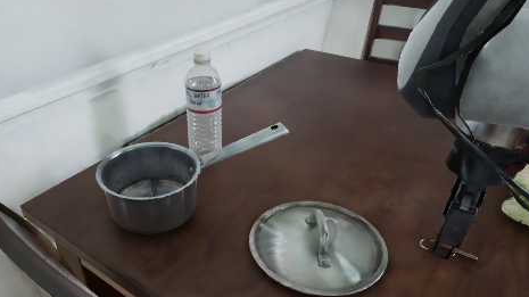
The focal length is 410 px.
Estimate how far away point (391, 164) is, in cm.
76.5
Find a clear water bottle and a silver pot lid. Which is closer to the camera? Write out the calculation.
Clear water bottle: pixel (203, 137), depth ≈ 75.4 cm
Silver pot lid: pixel (324, 267), depth ≈ 55.0 cm
Comparison: 55.0 < 75.4
Answer: silver pot lid
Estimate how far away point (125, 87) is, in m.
0.795
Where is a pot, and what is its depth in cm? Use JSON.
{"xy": [123, 176], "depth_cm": 68.1}
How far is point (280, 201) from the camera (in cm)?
68.3
